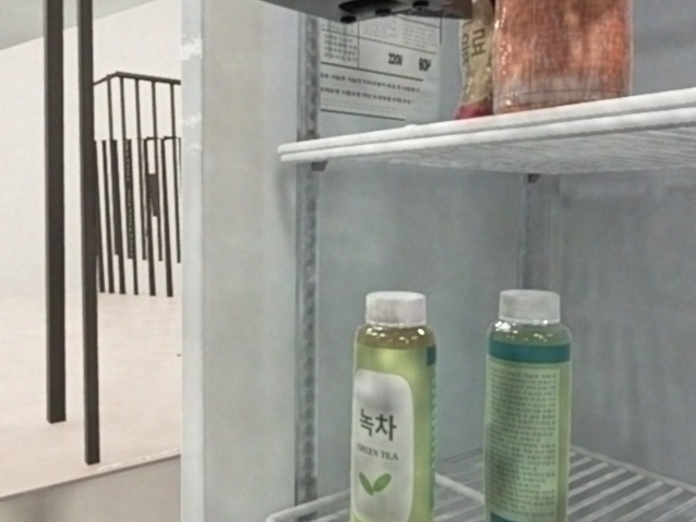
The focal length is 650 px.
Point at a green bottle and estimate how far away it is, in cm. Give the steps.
Location: (516, 510)
Edge pixels: (484, 432), (569, 434)
Span in pixels = sqrt((569 - 484)^2 + (434 - 432)^2) = 85 px
Physical span: about 5.5 cm
Distance from the camera = focal length * physical span / span in pixels = 650 * 5.5 / 85 = 42.1 cm
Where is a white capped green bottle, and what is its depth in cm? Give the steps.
Location: (409, 401)
Edge pixels: (352, 434), (436, 434)
Span in pixels = 436 - 352 = 84 px
Physical span: about 5.5 cm
Distance from the camera = focal length * physical span / span in pixels = 650 * 5.5 / 84 = 42.6 cm
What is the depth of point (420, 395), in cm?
41.2
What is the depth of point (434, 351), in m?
0.42
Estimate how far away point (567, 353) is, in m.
0.43
